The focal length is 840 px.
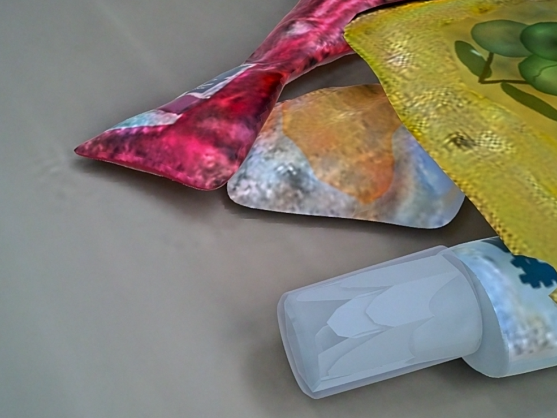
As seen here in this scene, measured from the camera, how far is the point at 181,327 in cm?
29.1

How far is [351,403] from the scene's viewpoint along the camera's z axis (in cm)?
26.7

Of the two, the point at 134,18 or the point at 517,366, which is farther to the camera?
the point at 134,18

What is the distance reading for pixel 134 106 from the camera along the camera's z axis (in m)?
0.38

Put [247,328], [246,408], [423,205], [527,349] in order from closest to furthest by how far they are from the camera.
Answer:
[527,349] < [246,408] < [247,328] < [423,205]

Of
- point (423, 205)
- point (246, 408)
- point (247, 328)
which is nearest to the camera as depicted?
point (246, 408)

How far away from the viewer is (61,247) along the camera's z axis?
1.046ft

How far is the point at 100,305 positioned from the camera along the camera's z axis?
0.981 ft

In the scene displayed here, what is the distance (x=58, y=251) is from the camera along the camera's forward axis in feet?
1.04

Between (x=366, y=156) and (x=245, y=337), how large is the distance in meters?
0.09

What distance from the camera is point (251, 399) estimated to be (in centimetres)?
27.0

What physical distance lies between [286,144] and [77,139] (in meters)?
0.10

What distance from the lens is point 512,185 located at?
27.9cm

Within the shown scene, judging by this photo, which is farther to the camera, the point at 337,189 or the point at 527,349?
the point at 337,189

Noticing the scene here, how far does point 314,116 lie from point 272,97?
1.8cm

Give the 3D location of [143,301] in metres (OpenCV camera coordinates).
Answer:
(-0.048, 0.033, 0.299)

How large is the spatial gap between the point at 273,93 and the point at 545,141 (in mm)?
108

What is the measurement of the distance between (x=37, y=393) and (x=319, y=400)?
92mm

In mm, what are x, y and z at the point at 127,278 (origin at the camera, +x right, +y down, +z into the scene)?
(-55, 25, 307)

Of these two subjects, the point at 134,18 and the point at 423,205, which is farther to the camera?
the point at 134,18

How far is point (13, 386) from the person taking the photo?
27.8cm

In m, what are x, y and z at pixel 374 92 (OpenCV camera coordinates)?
(0.040, -0.048, 0.350)

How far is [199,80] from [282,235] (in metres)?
0.10
